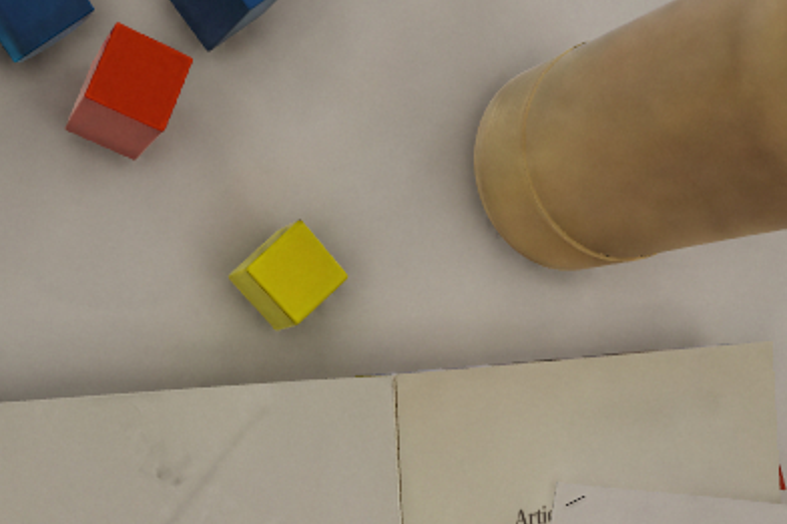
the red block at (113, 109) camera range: 42.0 cm
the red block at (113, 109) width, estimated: 3.2 cm
